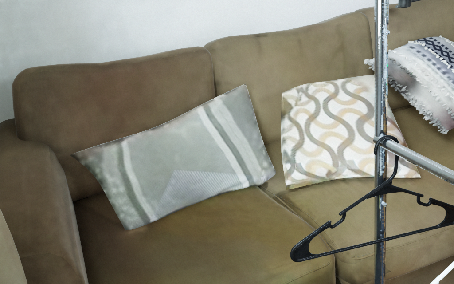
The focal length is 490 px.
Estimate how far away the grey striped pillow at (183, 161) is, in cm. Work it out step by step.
Actual size ≈ 57.1 cm
Edge pixels: (105, 194), (259, 131)
Size in the image = √((259 - 105)² + (194 - 131)²) = 166 px
Depth = focal length × actual size / size in the image = 490 × 57.1 / 166 = 168.5 cm
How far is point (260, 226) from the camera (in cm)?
142.1
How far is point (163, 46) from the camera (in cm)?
210.2
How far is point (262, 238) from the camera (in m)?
1.37
